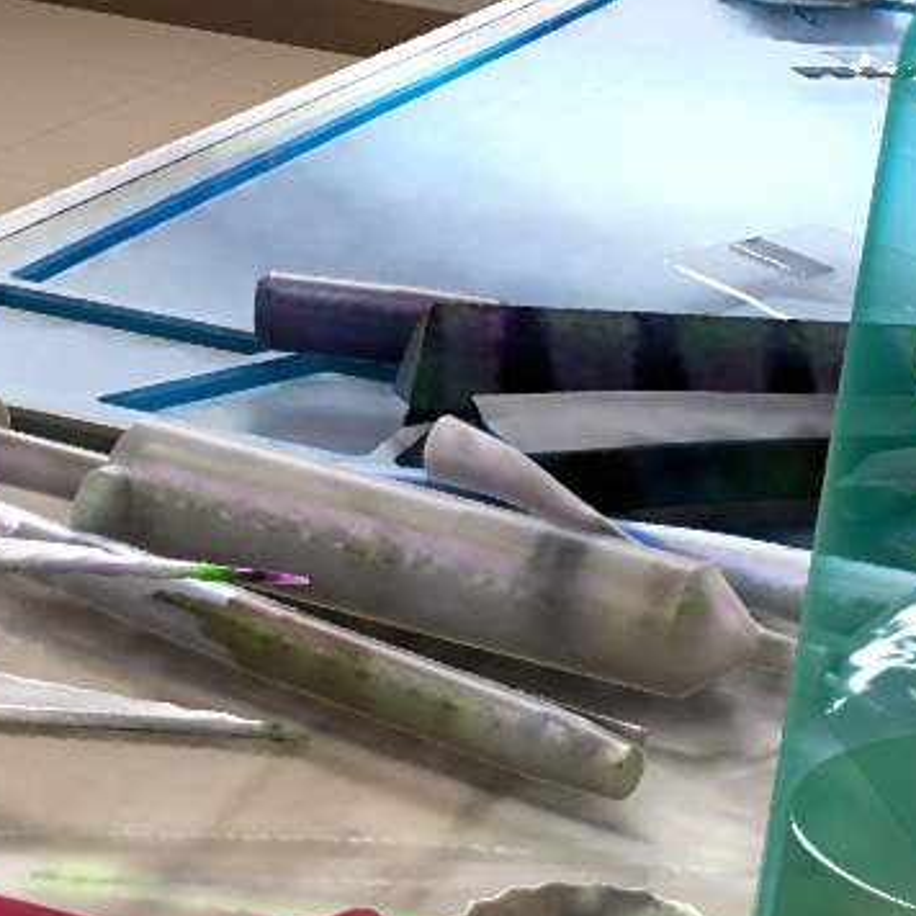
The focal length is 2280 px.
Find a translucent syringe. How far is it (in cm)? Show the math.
Pixel: (397, 557)
Edges: (344, 612), (381, 476)
Apparent span = sqrt((381 - 344)^2 + (612 - 476)^2) = 141 px
Actual span ≈ 1.8 cm
Distance = focal length * actual span / apparent span = 2280 * 1.8 / 141 = 29.1 cm
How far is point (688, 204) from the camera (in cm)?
49.1
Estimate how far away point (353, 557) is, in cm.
28.8
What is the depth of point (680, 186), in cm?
50.4
